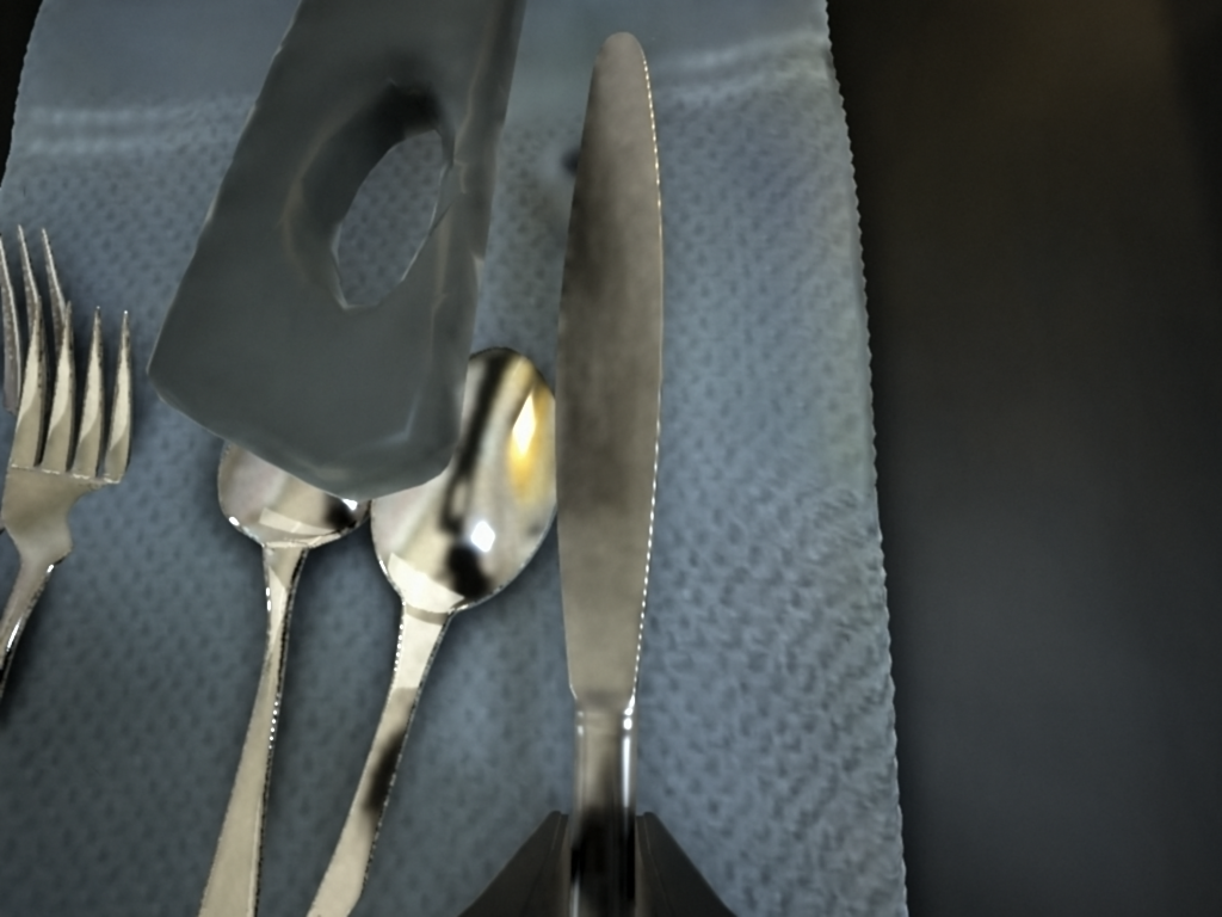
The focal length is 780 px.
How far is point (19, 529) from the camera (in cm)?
16.7
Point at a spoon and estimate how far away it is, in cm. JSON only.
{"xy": [304, 512], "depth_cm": 15.4}
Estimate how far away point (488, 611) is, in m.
0.159
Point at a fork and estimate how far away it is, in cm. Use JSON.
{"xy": [41, 551], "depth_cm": 16.6}
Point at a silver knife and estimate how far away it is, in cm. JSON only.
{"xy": [617, 263], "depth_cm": 12.9}
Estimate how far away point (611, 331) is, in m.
0.127
